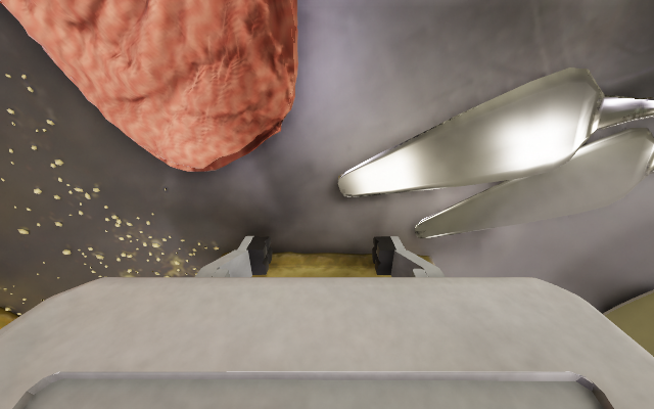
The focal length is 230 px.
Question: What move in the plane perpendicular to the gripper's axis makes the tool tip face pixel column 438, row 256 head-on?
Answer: Right: 0.084 m; down: 0.018 m.

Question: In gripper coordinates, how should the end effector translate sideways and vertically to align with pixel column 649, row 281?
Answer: Right: 0.261 m; down: 0.047 m.

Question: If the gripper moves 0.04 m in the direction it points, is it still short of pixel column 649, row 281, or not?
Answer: No.

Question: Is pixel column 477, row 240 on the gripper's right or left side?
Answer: Right.

